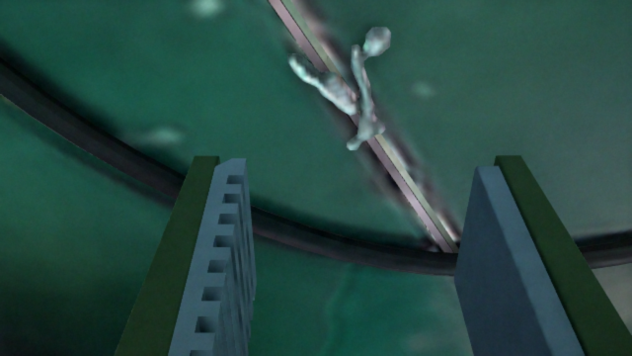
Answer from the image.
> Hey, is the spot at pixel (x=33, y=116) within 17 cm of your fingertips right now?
Yes
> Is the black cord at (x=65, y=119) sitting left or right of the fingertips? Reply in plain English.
It's left for the black cord at (x=65, y=119).
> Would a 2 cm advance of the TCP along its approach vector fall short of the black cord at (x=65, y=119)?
Yes
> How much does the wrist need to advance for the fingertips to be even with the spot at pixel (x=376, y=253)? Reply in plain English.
4.1 cm or so.
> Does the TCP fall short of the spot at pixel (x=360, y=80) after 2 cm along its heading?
Yes
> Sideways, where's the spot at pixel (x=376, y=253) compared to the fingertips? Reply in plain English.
It's 1.0 cm right.
